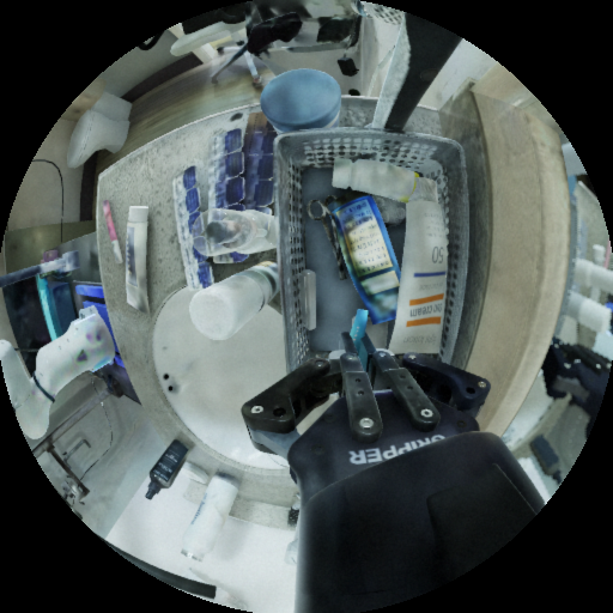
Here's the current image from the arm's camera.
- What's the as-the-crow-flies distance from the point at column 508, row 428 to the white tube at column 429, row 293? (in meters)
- 0.13 m
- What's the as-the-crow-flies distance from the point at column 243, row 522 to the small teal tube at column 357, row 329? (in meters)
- 0.69 m
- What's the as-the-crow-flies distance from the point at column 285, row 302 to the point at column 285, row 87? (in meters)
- 0.19 m
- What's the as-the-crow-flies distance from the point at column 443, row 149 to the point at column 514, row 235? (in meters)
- 0.10 m
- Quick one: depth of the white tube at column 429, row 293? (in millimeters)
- I'd estimate 161 mm.
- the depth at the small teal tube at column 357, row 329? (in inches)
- 6 in from the camera.
